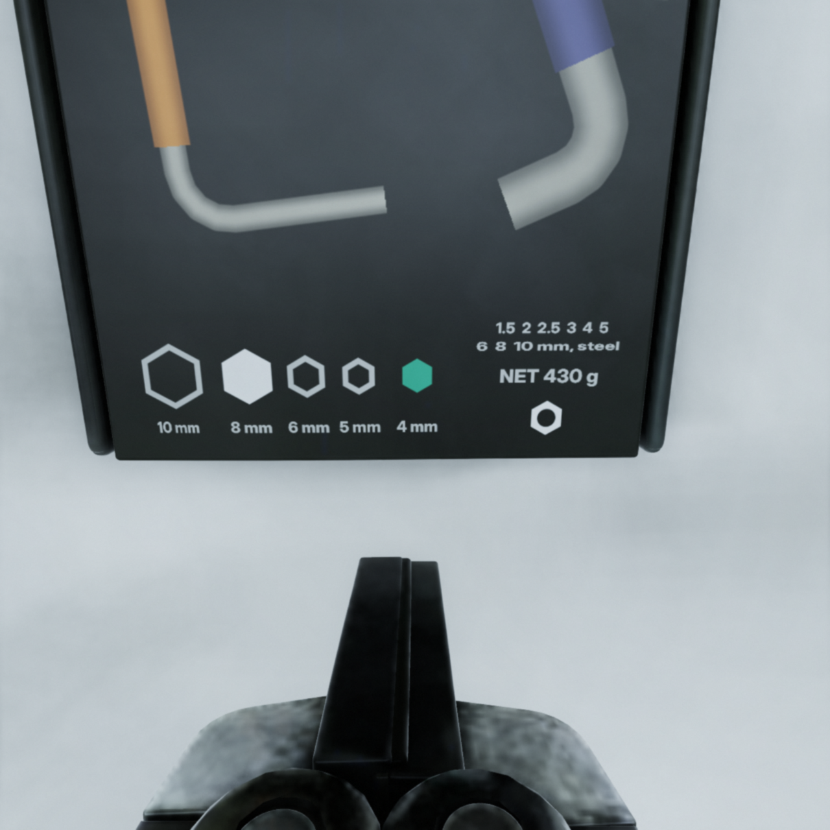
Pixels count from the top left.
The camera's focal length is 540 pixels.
Where along the depth axis is the spot at pixel (x=465, y=345), counting from the camera in centimetres?
Answer:
8.7 centimeters
Q: Based on the wrist camera image, which vertical direction must the end effector shift to point directly at the spot at pixel (x=465, y=345)?
Answer:
up
What lateral offset do the fingertips have to make up to be aligned with the spot at pixel (x=375, y=312) in centimetres?
Answer:
0.4 centimeters left
How much do I need to move up or down, in my own frame, to center the gripper on the spot at pixel (x=375, y=312) in centimetres?
Answer:
4.4 centimeters up
Along the gripper's pointing direction, would the spot at pixel (x=375, y=312) lie beyond a 3 centimeters advance?
Answer:
no
